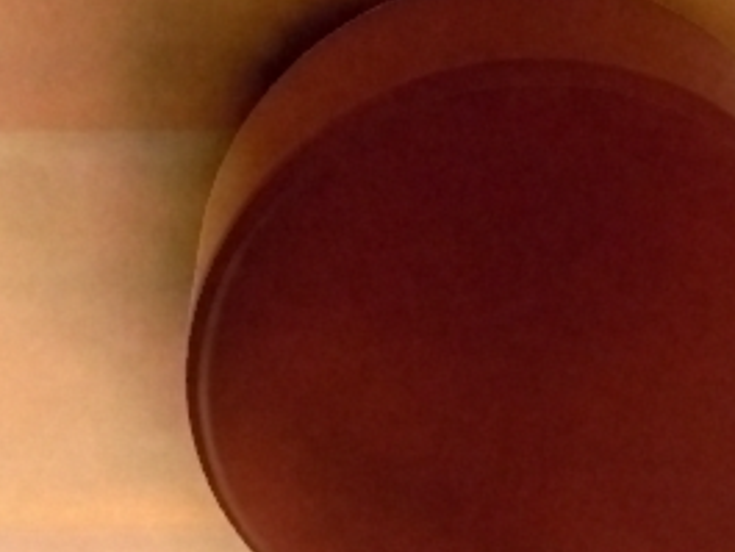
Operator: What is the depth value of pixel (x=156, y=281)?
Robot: I'd say 13.2 cm.
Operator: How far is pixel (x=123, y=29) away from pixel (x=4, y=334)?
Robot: Roughly 2.3 cm in a straight line.
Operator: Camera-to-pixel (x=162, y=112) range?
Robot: I'd say 12.7 cm.
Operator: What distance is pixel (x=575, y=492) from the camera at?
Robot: That's 12.1 cm.
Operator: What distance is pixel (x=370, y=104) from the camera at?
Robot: It's about 11.1 cm away.
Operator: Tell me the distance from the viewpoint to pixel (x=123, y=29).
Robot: Roughly 12.4 cm from the viewpoint.
